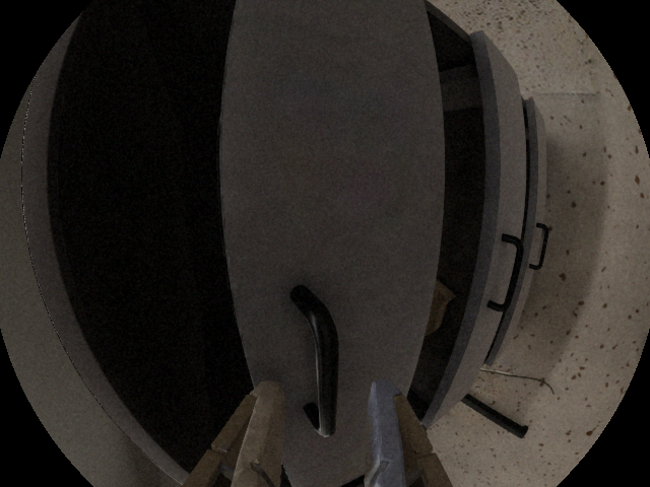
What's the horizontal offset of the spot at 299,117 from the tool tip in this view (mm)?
11 to the left
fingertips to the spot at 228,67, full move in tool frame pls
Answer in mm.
37 to the left, 136 up and 7 forward
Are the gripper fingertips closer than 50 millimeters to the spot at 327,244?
no
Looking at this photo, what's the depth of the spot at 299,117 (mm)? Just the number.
82
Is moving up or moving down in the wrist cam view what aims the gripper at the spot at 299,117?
up
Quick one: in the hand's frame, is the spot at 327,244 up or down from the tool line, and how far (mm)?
63 up
